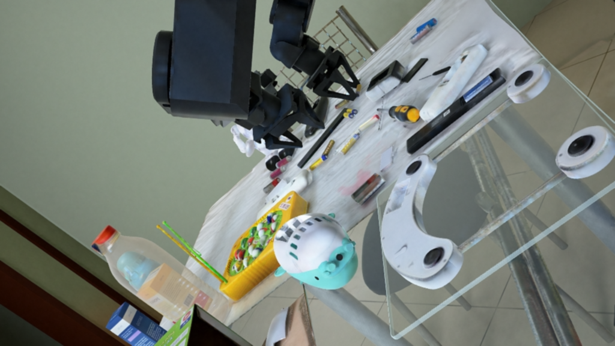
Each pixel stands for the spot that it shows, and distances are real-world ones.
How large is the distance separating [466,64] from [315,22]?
2113 millimetres

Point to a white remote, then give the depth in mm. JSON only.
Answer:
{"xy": [456, 75], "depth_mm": 825}

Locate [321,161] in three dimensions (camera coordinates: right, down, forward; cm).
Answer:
(2.6, -2.1, 110.4)

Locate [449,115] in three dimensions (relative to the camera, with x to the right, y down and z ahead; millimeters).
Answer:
(191, -78, 777)

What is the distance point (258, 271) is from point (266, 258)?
29mm

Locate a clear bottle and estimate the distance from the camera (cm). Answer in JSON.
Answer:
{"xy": [148, 276], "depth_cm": 89.1}

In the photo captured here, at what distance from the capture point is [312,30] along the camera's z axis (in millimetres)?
2869

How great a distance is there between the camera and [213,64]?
2.003ft

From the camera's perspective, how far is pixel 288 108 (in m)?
0.968

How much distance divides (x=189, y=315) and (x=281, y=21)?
2.145ft

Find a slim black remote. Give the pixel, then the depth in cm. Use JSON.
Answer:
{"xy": [460, 105], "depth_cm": 77.1}

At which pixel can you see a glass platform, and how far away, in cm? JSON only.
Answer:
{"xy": [540, 158], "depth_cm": 56.6}

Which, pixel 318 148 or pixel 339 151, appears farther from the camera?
pixel 318 148

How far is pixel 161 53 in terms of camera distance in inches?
24.05

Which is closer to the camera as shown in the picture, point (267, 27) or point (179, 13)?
point (179, 13)

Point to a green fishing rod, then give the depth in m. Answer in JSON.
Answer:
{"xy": [196, 254], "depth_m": 0.928}

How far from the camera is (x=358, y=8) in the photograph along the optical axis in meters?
2.812

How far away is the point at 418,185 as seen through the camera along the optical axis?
0.694 m

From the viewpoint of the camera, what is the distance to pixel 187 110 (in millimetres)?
637

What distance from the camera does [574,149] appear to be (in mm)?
505

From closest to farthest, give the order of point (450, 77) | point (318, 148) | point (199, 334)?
point (199, 334) → point (450, 77) → point (318, 148)

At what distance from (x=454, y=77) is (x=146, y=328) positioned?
69.3 centimetres
